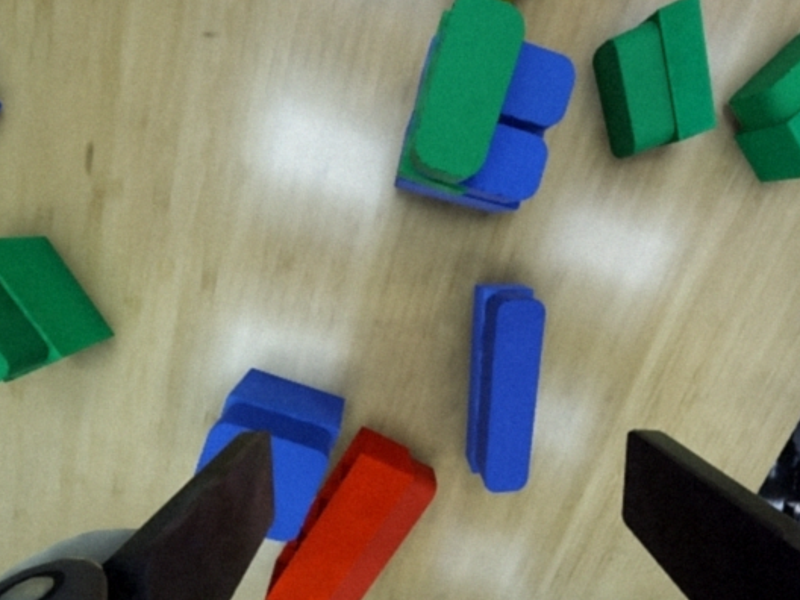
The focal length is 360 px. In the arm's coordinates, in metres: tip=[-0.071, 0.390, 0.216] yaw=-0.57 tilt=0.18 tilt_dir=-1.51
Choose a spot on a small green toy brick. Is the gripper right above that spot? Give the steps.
Small green toy brick: pixel (662, 111)
Spot straight below the gripper: (401, 315)
Offset right in the picture ≈ 0.136 m
Offset up in the picture ≈ 0.113 m
Picture right, in the arm's axes = (cos(yaw), sin(yaw)) = (cos(-0.57), sin(-0.57)) = (0.842, -0.540)
Picture up, in the arm's axes = (-sin(yaw), cos(yaw)) = (0.540, 0.842)
Move = offset right * picture right + offset up * picture up = 0.136 * (0.842, -0.540) + 0.113 * (0.540, 0.842) = (0.176, 0.022) m
New position = tip + move = (-0.071, 0.390) + (0.176, 0.022) = (0.105, 0.412) m
Distance to move = sqrt(0.176^2 + 0.022^2) = 0.177 m
Lined up (within 0.02 m)? 0.177 >= 0.02, so no
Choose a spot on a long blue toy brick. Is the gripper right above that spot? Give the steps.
Long blue toy brick: pixel (497, 388)
Spot straight below the gripper: (401, 315)
Offset right in the picture ≈ 0.052 m
Offset up in the picture ≈ -0.034 m
Picture right, in the arm's axes = (cos(yaw), sin(yaw)) = (cos(-0.57), sin(-0.57)) = (0.842, -0.540)
Picture up, in the arm's axes = (-sin(yaw), cos(yaw)) = (0.540, 0.842)
Move = offset right * picture right + offset up * picture up = 0.052 * (0.842, -0.540) + (-0.034) * (0.540, 0.842) = (0.025, -0.057) m
New position = tip + move = (-0.071, 0.390) + (0.025, -0.057) = (-0.046, 0.333) m
Distance to move = sqrt(0.025^2 + (-0.057)^2) = 0.062 m
Lined up (within 0.02 m)? 0.062 >= 0.02, so no
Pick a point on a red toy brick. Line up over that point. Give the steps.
Red toy brick: pixel (318, 573)
Spot straight below the gripper: (401, 315)
Offset right in the picture ≈ -0.059 m
Offset up in the picture ≈ -0.164 m
Picture right, in the arm's axes = (cos(yaw), sin(yaw)) = (cos(-0.57), sin(-0.57)) = (0.842, -0.540)
Picture up, in the arm's axes = (-sin(yaw), cos(yaw)) = (0.540, 0.842)
Move = offset right * picture right + offset up * picture up = -0.059 * (0.842, -0.540) + (-0.164) * (0.540, 0.842) = (-0.138, -0.106) m
New position = tip + move = (-0.071, 0.390) + (-0.138, -0.106) = (-0.209, 0.284) m
Distance to move = sqrt((-0.138)^2 + (-0.106)^2) = 0.174 m
Lined up already (within 0.02 m)? 0.174 >= 0.02, so no
